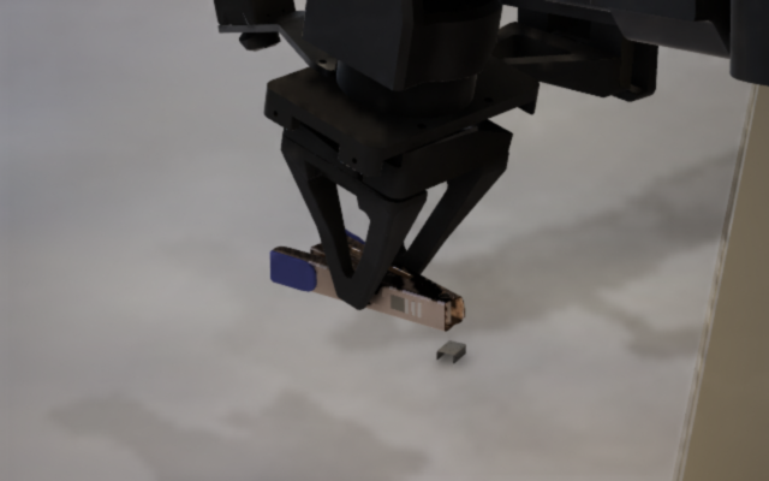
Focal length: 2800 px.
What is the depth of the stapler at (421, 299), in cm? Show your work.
True size ≈ 1.9 cm
Edges: (410, 320), (431, 281)
Size in the image = √((431 - 410)² + (320 - 281)²) = 44 px
Depth = focal length · true size / size in the image = 2800 · 1.9 / 44 = 120.9 cm
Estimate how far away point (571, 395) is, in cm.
124.1
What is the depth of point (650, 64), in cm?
131.4
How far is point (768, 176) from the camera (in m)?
2.872
